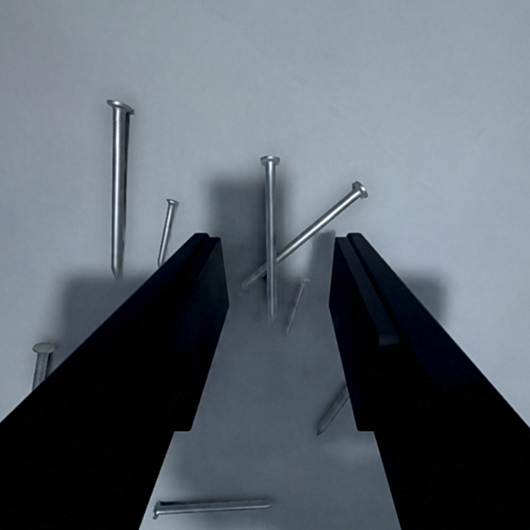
Distance of the short grey nail located at (167, 227) from the gripper fingertips? The fingertips are 4.7 centimeters from the short grey nail located at (167, 227).
Distance between end-effector fingertips and pixel (454, 140)? About 7.5 centimeters straight-line.
Operator question: how far should I jog the arm left/right and up/down to center on pixel (150, 143)? 4.3 centimeters left and 3.1 centimeters up in the gripper frame.
Aligning with pixel (299, 75). Lateral correction? Vertical correction? It needs 0.7 centimeters right and 4.9 centimeters up.
Tell me how far the end effector's fingertips are from the long grey nail located at (273, 260). The long grey nail located at (273, 260) is 1.8 centimeters away.
Looking down the gripper's axis, how far ahead of the tips is pixel (299, 75)? Still 4.0 centimeters.
Forward distance along the gripper's axis, fingertips to pixel (150, 143)? 3.5 centimeters forward.
